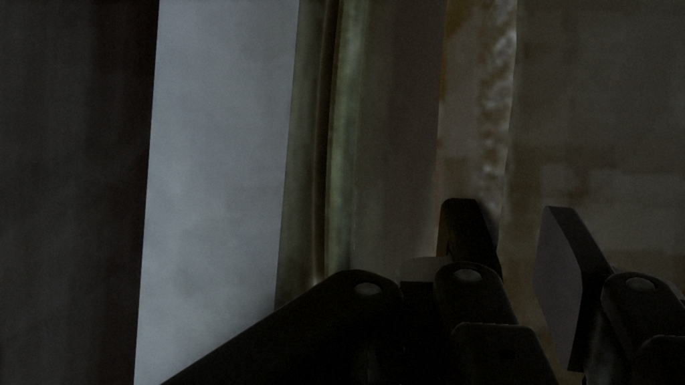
The estimated depth of the spot at (228, 89) from the camera is 13.1 cm.
The distance separating the spot at (510, 176) and the spot at (228, 89) is roughly 31.4 cm.
The real-world distance between the spot at (653, 95) and the spot at (548, 224) is approximately 27.9 cm.
Along the camera's viewing axis, the spot at (271, 381) is 9.2 cm out.
From the lens, the spot at (548, 224) is about 15.8 cm away.
Given the spot at (407, 71) and the spot at (510, 176), the farther one from the lens is the spot at (510, 176).
The spot at (653, 95) is at a depth of 39.7 cm.
The spot at (678, 167) appears at a camera distance of 39.6 cm.
